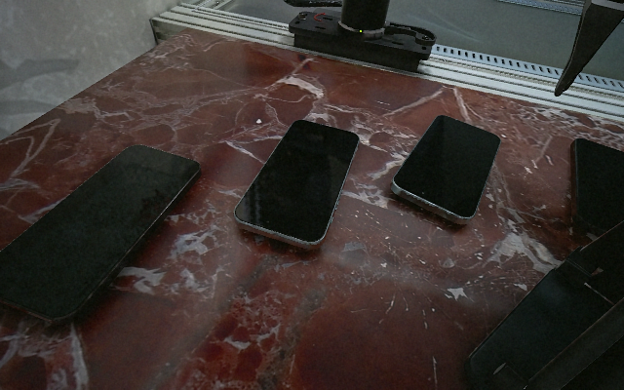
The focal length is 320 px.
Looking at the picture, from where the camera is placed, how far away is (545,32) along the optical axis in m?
0.622

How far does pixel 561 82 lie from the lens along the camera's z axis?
0.267 meters

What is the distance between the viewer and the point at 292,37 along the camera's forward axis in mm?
501

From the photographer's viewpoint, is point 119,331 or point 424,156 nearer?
point 119,331

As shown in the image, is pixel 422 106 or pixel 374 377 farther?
pixel 422 106

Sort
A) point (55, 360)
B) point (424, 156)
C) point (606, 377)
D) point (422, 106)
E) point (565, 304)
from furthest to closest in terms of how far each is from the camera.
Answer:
point (422, 106) → point (424, 156) → point (565, 304) → point (55, 360) → point (606, 377)

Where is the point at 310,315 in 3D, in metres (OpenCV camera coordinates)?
(-0.001, 0.076, 0.201)

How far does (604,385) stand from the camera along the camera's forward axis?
145 mm

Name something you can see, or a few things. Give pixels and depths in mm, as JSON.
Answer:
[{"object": "black phone", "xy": [454, 191], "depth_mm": 269}]

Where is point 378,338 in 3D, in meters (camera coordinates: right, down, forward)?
(0.041, 0.087, 0.194)

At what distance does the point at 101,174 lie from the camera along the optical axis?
0.253 metres

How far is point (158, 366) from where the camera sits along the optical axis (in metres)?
0.175

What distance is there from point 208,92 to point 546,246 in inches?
14.27

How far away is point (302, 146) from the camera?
29.7 cm

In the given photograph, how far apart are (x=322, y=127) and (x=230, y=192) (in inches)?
4.62

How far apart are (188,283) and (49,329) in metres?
0.077

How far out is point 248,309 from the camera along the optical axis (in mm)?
200

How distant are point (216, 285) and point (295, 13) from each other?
54.6cm
